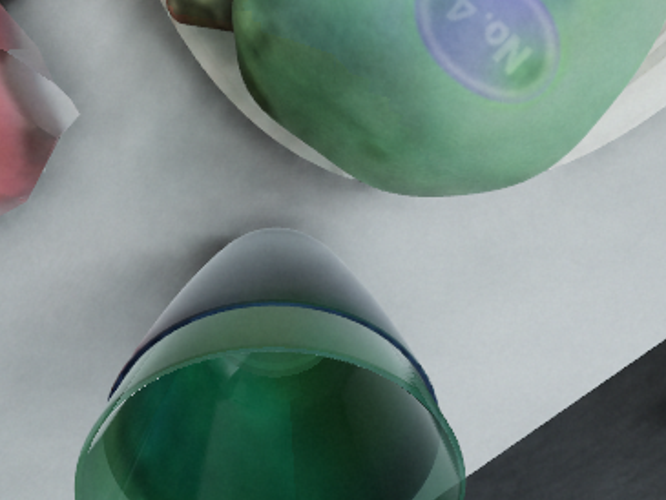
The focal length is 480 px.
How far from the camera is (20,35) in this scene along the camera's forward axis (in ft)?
0.409

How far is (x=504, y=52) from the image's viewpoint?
8.2cm

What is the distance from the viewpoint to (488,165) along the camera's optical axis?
98 mm

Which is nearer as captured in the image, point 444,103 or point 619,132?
point 444,103

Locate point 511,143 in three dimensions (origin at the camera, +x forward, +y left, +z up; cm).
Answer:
(9.2, -3.1, 1.9)

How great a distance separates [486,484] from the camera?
1.487 metres

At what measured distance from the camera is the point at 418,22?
0.083m

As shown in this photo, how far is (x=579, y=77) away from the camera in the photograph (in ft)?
0.276

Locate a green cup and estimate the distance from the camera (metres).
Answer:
(236, 440), 0.147 metres

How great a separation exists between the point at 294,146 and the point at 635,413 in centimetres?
161.6

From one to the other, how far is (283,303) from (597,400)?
1.546 m

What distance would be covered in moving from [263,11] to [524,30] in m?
0.048

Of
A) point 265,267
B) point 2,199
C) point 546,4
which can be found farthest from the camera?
point 2,199

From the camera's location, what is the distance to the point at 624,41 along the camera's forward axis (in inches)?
3.26

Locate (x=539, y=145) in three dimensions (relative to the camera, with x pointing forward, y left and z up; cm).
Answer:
(9.4, -3.7, 1.9)

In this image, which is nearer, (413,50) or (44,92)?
(413,50)

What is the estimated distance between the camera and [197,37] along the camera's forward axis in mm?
128
